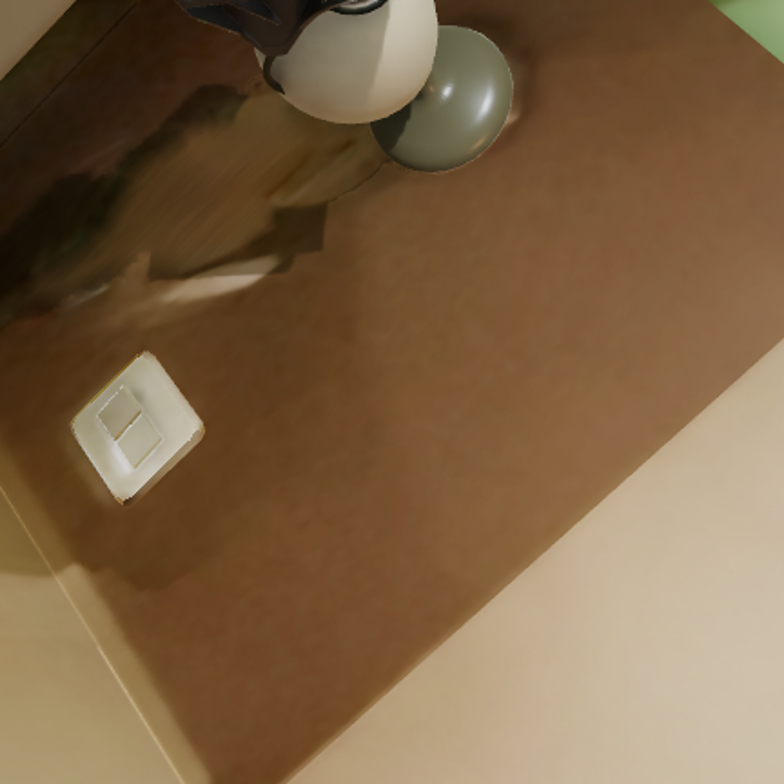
Input: In this image, is the wall switch plate at 184,434 narrower than 8 inches?
a. No b. Yes
Output: b
